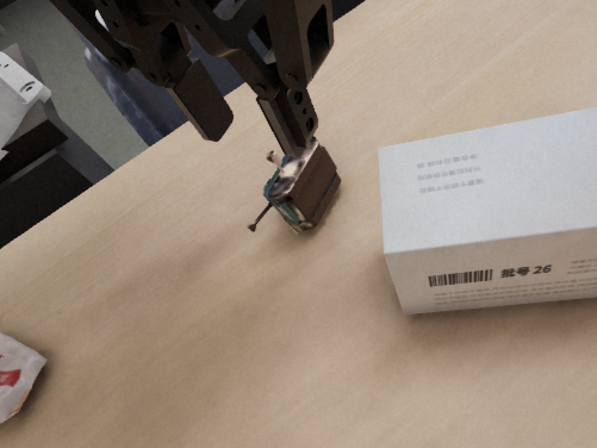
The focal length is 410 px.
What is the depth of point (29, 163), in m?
0.38
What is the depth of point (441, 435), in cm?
18.1
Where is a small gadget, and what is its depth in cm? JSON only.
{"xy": [310, 179], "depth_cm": 24.1}
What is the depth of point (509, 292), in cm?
19.0
